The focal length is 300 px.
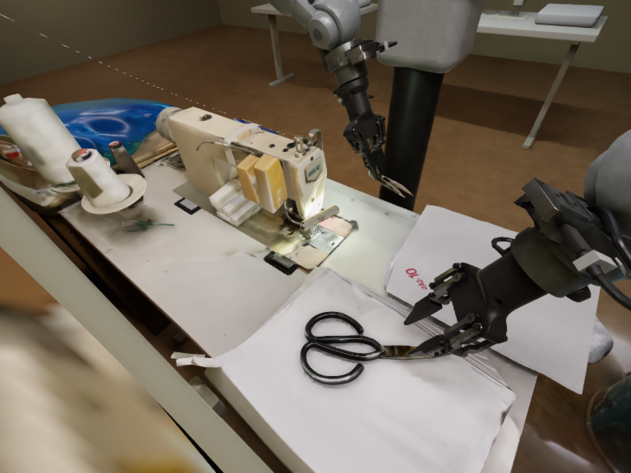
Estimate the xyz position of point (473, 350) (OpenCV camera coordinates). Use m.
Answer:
(0.169, 0.122, 0.325)

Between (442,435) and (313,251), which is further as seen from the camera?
(313,251)

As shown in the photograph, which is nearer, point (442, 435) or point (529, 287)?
point (529, 287)

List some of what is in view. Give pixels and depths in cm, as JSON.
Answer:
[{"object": "rounded elongated bar", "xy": [317, 218], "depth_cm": 61.0}, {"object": "thin thread cone", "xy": [92, 181], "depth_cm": 59.8}, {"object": "metal thread snips", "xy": [391, 185], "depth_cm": 63.7}, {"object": "white sewing machine", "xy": [200, 135], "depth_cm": 67.7}, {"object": "black scissors", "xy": [403, 351], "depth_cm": 43.5}, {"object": "thick thread cone", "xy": [34, 122], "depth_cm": 59.5}]

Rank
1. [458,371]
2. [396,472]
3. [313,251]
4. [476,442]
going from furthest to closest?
1. [313,251]
2. [458,371]
3. [476,442]
4. [396,472]

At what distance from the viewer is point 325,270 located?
1.928 ft

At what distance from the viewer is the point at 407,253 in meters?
0.636

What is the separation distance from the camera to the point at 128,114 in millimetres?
1115

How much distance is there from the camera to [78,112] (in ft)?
3.597

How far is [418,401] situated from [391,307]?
0.140m

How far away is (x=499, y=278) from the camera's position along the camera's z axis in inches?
11.55

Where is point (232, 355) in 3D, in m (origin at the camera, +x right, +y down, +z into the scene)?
(-0.117, 0.168, 0.426)

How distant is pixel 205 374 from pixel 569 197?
485 mm

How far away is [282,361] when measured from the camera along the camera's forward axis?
43.9cm

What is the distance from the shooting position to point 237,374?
0.396m

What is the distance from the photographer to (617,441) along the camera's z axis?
0.915 meters

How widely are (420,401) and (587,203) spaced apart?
301 millimetres

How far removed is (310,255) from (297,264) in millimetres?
36
